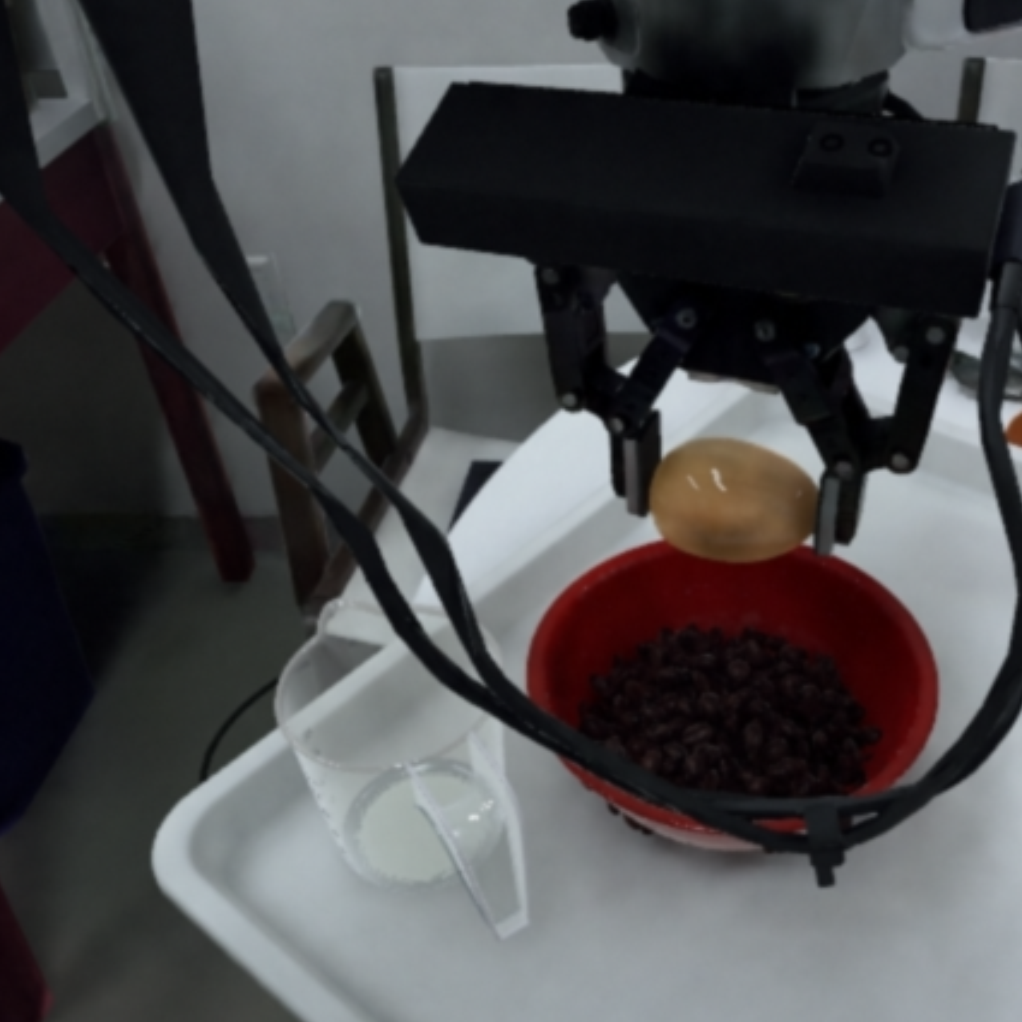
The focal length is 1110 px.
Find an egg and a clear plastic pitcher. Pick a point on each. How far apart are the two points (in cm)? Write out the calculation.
Egg: at (761, 518), depth ~ 39.1 cm
Clear plastic pitcher: at (434, 780), depth ~ 38.5 cm
Difference across the image ~ 14.6 cm
Depth difference = 39.1 - 38.5 = 0.6 cm
Total distance = sqrt(difference across the image**2 + depth difference**2) = sqrt(14.6**2 + 0.6**2) = 14.6 cm
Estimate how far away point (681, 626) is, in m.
0.513
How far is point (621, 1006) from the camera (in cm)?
39.2
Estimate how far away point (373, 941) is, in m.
0.415
